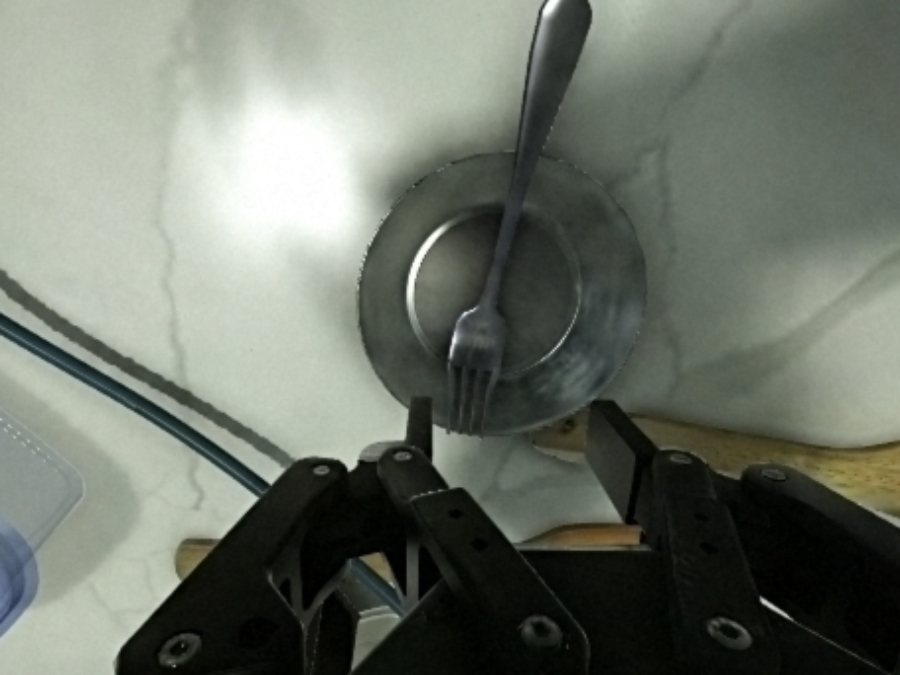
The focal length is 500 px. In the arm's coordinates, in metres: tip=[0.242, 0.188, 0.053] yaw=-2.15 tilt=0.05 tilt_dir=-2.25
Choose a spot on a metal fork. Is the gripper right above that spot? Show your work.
Metal fork: pixel (571, 8)
Going straight down, the gripper lands at: (472, 345)
Offset right in the picture ≈ 0.025 m
Offset up in the picture ≈ 0.137 m
Picture right, in the arm's axes = (cos(yaw), sin(yaw)) = (cos(-2.15), sin(-2.15)) = (-0.547, -0.837)
Picture up, in the arm's axes = (-sin(yaw), cos(yaw)) = (0.837, -0.547)
Move = offset right * picture right + offset up * picture up = 0.025 * (-0.547, -0.837) + 0.137 * (0.837, -0.547) = (0.101, -0.096) m
Target = tip + move = (0.242, 0.188) + (0.101, -0.096) = (0.343, 0.092) m
Length of the move = sqrt(0.101^2 + (-0.096)^2) = 0.139 m
Lined up (within 0.02 m)? 0.139 >= 0.02, so no
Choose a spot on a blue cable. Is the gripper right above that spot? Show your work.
Blue cable: pixel (81, 372)
Going straight down, the gripper lands at: (472, 345)
Offset right in the picture ≈ -0.180 m
Offset up in the picture ≈ -0.010 m
Picture right, in the arm's axes = (cos(yaw), sin(yaw)) = (cos(-2.15), sin(-2.15)) = (-0.547, -0.837)
Picture up, in the arm's axes = (-sin(yaw), cos(yaw)) = (0.837, -0.547)
Move = offset right * picture right + offset up * picture up = -0.180 * (-0.547, -0.837) + (-0.010) * (0.837, -0.547) = (0.090, 0.156) m
Target = tip + move = (0.242, 0.188) + (0.090, 0.156) = (0.332, 0.344) m
Length of the move = sqrt(0.090^2 + 0.156^2) = 0.180 m
Lined up (within 0.02 m)? 0.180 >= 0.02, so no
